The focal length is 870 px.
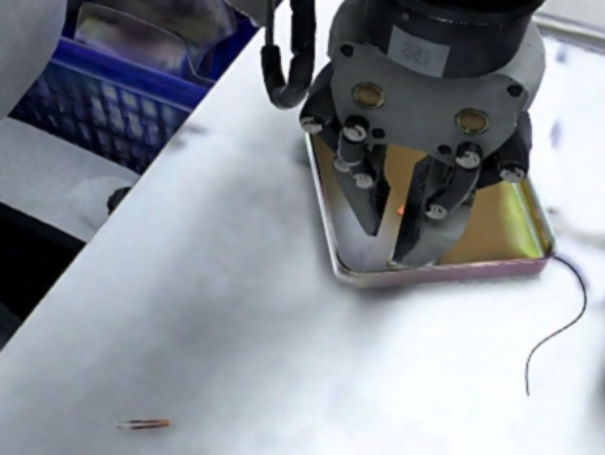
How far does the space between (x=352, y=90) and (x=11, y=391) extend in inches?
8.03

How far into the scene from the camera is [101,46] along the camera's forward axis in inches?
47.28

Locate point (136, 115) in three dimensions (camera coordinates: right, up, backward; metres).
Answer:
(-0.201, 0.135, -1.050)

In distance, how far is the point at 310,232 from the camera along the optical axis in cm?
45.8

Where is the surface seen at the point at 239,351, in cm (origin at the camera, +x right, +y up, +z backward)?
(-3.0, -5.8, -41.1)

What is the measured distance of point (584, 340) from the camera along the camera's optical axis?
1.420 ft

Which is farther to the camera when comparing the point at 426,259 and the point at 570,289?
the point at 570,289

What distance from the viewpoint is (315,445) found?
0.39 meters

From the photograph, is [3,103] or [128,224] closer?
[128,224]

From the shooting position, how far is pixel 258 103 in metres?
0.51

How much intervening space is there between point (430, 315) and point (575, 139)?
0.527ft

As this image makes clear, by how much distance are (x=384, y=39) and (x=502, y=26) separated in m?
0.04

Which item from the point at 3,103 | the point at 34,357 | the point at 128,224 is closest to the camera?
the point at 34,357

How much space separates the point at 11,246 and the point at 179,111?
9.52 inches

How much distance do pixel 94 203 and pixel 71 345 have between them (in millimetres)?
546

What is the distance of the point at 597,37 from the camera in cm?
57.5

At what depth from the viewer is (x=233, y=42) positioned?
55.32 inches

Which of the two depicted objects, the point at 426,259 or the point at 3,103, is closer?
the point at 426,259

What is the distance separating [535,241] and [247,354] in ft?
0.55

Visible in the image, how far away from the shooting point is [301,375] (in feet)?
1.33

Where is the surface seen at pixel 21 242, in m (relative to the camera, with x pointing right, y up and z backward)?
(-0.306, -0.016, -0.940)

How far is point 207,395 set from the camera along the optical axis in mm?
396

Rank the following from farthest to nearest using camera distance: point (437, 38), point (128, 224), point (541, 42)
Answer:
point (128, 224), point (541, 42), point (437, 38)
